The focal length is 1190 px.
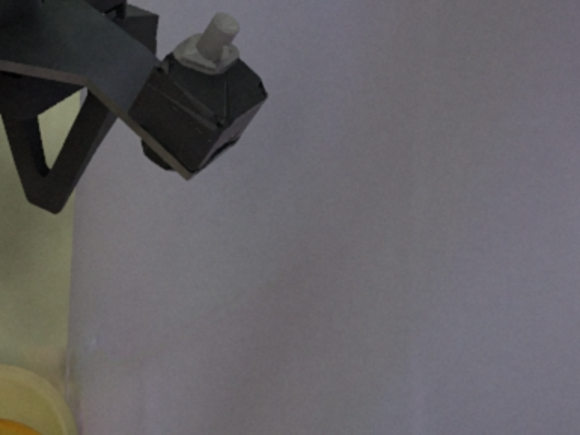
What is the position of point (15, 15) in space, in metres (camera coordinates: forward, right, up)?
(0.339, -0.078, 0.058)

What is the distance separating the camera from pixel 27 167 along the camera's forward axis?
0.436m

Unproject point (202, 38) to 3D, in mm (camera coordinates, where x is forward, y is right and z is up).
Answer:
(309, -23, 47)

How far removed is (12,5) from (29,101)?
0.100 feet

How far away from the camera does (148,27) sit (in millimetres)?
397

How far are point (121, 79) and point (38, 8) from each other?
0.148 ft

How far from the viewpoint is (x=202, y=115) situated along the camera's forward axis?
0.305 meters

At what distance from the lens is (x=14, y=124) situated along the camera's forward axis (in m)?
0.430

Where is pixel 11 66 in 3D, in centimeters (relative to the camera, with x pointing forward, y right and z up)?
(32.2, -7.6, 4.1)

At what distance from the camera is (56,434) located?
1.610 ft

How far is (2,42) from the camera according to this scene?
0.329 metres

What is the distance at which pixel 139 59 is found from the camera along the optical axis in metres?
0.333

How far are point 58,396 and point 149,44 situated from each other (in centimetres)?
16.7

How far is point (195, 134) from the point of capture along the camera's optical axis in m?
0.309

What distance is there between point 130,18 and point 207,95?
0.094 metres

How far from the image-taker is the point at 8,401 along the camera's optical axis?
19.33 inches
